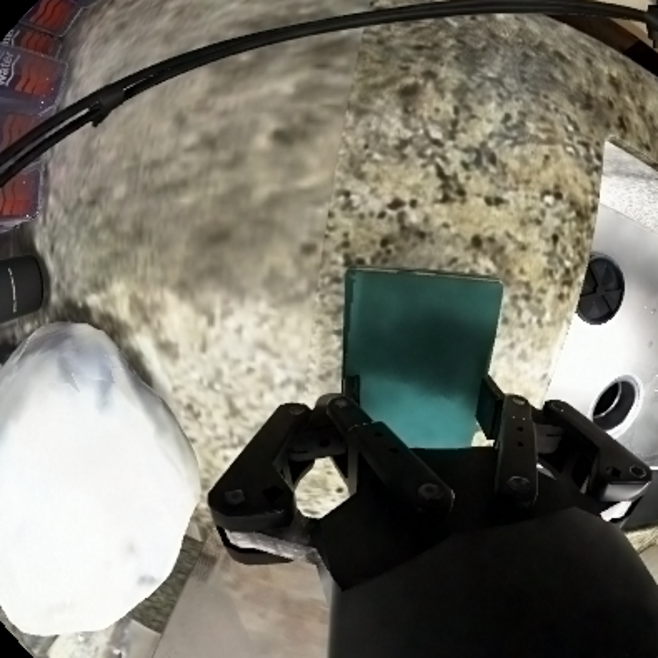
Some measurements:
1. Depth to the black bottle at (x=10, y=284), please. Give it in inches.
8.7 inches
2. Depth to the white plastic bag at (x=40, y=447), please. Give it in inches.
5.1 inches
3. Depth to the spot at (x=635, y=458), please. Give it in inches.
2.5 inches
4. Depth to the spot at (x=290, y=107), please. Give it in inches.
6.9 inches
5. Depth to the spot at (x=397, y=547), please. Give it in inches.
2.3 inches
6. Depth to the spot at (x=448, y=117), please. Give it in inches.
6.2 inches
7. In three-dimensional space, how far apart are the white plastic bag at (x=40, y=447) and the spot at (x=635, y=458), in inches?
11.6 inches
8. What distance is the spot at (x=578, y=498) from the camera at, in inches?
2.4 inches
